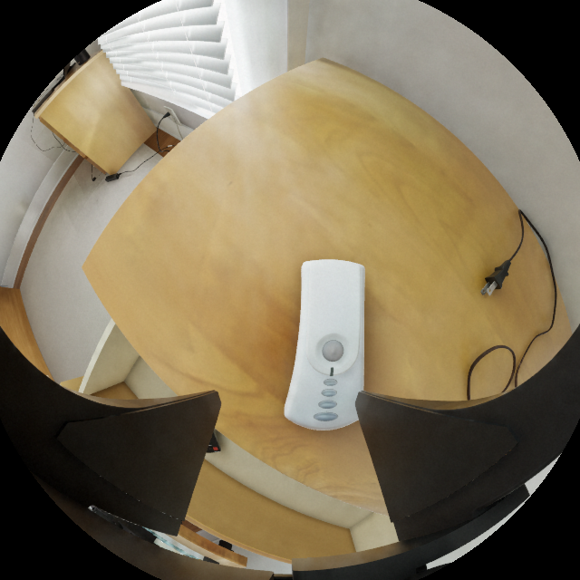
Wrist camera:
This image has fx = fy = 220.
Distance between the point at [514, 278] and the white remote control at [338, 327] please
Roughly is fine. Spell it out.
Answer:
twenty-seven centimetres
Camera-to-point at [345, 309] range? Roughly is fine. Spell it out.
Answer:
fourteen centimetres
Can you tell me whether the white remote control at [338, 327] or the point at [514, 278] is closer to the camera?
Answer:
the white remote control at [338, 327]
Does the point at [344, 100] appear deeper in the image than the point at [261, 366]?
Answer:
yes
